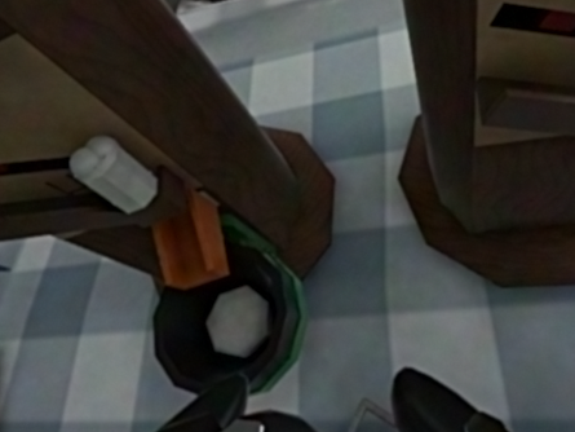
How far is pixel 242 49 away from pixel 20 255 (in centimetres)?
25.5

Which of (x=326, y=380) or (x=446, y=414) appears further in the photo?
(x=326, y=380)

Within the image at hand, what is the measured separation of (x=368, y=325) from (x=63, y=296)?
0.234 meters

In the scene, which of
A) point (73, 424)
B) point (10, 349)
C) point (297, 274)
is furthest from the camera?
point (10, 349)

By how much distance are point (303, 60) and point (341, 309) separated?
0.674ft

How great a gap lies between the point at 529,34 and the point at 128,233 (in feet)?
0.597

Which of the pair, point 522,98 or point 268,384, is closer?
point 522,98

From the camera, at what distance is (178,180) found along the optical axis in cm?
17.5

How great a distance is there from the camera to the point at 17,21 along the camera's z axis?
0.110m

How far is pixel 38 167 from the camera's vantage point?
0.161 meters

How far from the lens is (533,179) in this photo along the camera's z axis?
0.166 metres

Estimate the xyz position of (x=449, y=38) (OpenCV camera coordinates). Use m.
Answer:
(0.045, -0.049, 0.112)

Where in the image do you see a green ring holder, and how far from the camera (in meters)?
[237,233], 0.214 meters

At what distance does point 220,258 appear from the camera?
0.611 ft

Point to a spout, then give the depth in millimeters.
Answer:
[189, 248], 192 millimeters

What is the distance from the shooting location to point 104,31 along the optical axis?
0.129m

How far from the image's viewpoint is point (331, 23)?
0.351m

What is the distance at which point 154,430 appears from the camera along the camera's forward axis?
0.274 metres

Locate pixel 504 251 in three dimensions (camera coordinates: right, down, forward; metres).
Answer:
(0.114, 0.019, 0.218)

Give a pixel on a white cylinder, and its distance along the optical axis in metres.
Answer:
(89,161), 0.141 metres
